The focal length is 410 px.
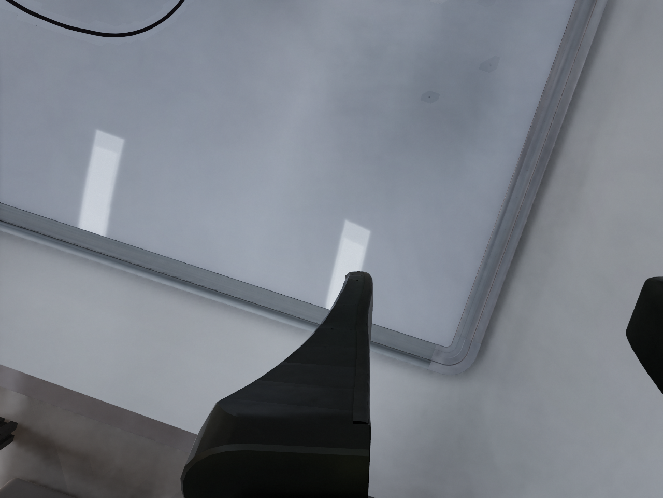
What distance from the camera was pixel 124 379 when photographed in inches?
11.34

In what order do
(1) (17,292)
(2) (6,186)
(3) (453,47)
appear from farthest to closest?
(1) (17,292) > (2) (6,186) > (3) (453,47)

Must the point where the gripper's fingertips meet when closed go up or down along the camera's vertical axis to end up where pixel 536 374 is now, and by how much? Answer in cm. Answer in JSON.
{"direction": "down", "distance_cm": 6.9}

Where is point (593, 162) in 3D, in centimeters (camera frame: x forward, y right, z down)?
(26.2, 16.6, -5.5)

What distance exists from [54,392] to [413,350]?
0.546 m

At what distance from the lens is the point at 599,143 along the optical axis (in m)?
0.261

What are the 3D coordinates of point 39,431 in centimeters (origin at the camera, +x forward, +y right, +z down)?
(58.8, -41.6, 25.9)

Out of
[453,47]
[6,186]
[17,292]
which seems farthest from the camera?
[17,292]

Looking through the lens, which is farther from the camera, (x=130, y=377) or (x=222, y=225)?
(x=130, y=377)

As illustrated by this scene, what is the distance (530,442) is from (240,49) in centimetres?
31.5

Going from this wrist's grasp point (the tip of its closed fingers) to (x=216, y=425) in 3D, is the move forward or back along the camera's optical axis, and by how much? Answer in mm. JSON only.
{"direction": "back", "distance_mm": 67}

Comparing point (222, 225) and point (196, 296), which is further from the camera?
point (196, 296)

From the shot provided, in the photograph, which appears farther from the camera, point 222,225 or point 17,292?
point 17,292

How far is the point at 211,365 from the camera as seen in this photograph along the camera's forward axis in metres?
0.285

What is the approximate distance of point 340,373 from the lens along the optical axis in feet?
0.226

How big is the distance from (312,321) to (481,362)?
11.7 centimetres

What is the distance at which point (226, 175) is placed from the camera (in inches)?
10.00

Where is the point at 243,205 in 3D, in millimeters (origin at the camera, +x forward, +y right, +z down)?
(256, -55, -27)

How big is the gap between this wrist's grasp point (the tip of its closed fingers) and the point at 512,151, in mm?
160

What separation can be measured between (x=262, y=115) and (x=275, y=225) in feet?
0.218

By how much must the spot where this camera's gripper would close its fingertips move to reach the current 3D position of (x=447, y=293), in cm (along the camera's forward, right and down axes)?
(13.8, 2.4, 1.3)

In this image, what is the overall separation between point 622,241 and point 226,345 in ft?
0.882

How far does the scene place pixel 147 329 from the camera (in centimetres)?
28.4

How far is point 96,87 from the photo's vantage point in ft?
0.823

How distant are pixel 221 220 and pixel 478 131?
6.53 inches

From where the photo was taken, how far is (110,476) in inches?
23.26

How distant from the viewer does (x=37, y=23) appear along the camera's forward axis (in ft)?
0.814
